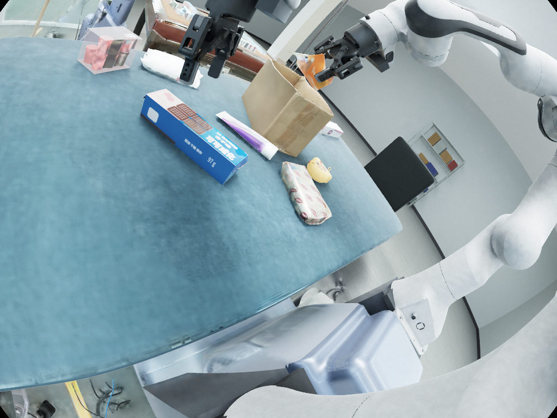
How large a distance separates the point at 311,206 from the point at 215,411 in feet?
1.268

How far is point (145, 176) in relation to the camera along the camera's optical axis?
0.294m

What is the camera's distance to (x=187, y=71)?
0.269 m

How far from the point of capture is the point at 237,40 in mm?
328

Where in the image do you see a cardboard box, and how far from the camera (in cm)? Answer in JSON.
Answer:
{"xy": [285, 115], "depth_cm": 50.2}

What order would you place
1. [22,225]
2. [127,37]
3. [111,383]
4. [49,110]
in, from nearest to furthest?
[22,225]
[49,110]
[127,37]
[111,383]

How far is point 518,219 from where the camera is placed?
285 millimetres

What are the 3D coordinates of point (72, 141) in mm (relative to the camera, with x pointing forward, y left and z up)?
(233, 294, 96)

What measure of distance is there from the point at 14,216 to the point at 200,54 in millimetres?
306

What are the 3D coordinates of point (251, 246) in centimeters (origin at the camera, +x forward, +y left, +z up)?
(34.7, 4.1, -5.6)

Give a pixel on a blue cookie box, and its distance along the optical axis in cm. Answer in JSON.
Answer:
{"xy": [214, 163], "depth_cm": 36.8}

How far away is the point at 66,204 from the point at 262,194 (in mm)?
329

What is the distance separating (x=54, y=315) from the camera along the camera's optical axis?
0.428 ft

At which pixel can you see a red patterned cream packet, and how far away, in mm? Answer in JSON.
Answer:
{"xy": [306, 208], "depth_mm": 457}

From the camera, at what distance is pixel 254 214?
393mm

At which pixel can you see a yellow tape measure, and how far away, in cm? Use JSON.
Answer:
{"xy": [316, 174], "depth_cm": 60.0}

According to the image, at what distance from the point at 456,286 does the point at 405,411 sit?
0.462 metres

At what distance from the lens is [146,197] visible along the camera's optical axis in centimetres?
27.7

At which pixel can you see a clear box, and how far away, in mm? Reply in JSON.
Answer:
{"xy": [96, 59], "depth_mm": 301}

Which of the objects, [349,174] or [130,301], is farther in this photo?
[349,174]

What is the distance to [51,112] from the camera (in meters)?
0.222
